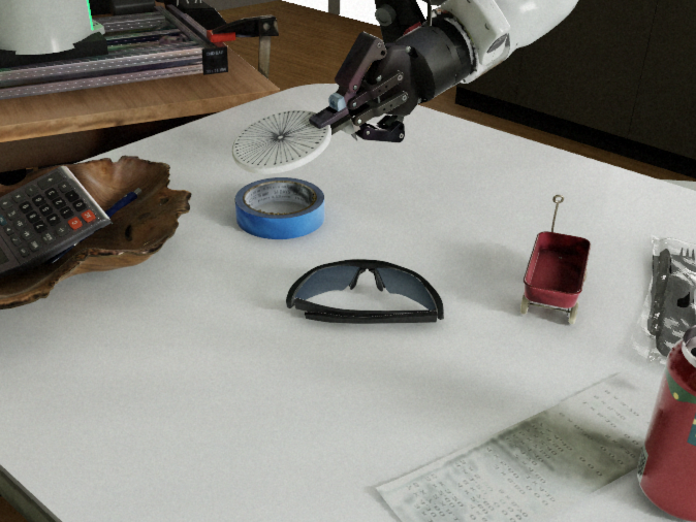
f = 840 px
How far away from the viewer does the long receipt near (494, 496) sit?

Approx. 566 mm

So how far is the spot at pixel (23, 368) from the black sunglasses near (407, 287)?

Approx. 336 mm

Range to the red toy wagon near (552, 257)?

Approx. 786 mm

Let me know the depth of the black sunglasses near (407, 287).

Approx. 765 mm

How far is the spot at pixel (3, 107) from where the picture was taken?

Approx. 1126 mm

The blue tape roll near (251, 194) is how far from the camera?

Approx. 903 mm

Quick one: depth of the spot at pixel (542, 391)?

Approx. 662 mm

